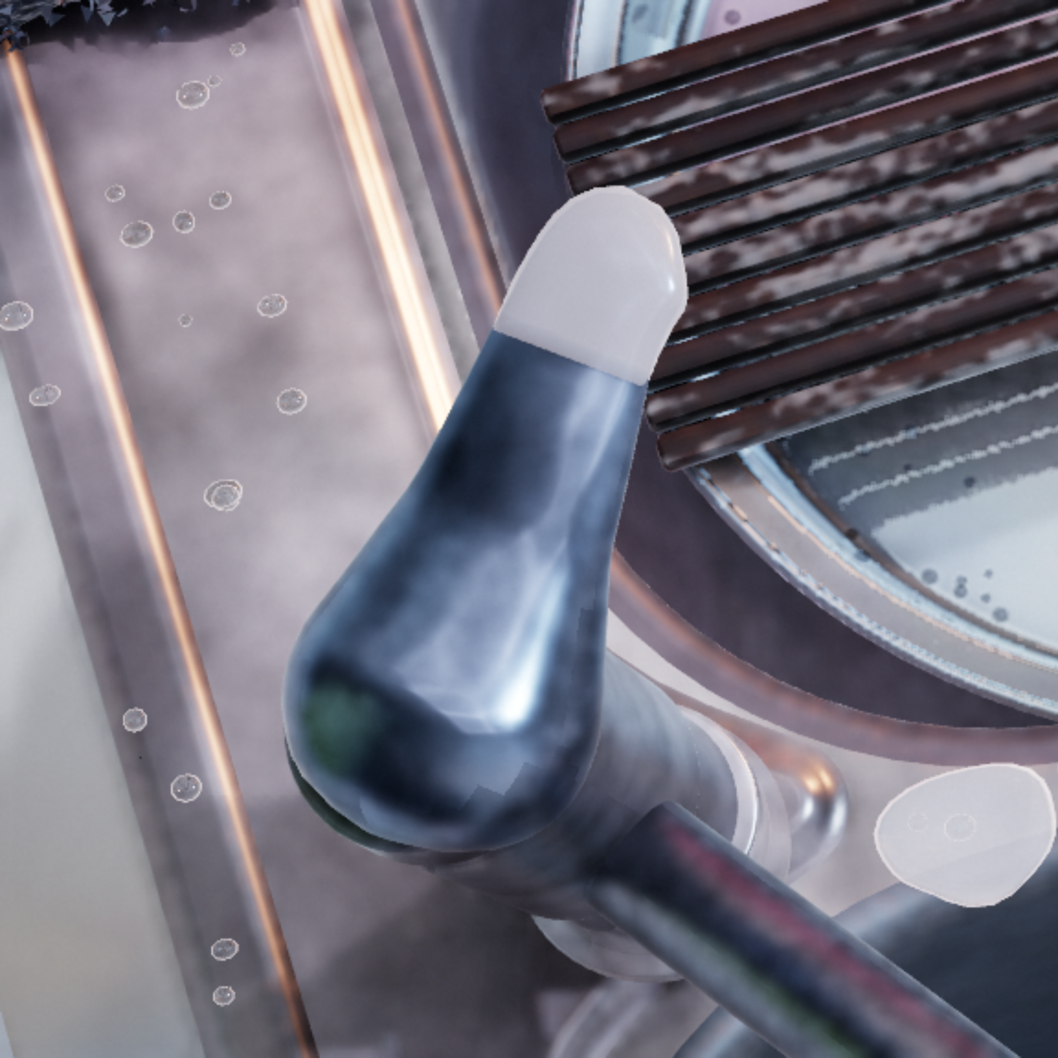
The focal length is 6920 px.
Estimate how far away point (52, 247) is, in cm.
126.2
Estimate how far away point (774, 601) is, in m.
1.442
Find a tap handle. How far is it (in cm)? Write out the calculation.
Location: (390, 754)
Opposite edges: (359, 844), (686, 299)
Span in the image = √((686 − 359)² + (844 − 299)²) = 636 px
Actual span ≈ 10.4 cm
Distance from the camera = focal length × actual span ÷ span in the image = 6920 × 10.4 ÷ 636 = 113.2 cm
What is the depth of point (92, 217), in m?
1.266
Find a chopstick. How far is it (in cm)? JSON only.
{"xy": [917, 35], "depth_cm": 136.5}
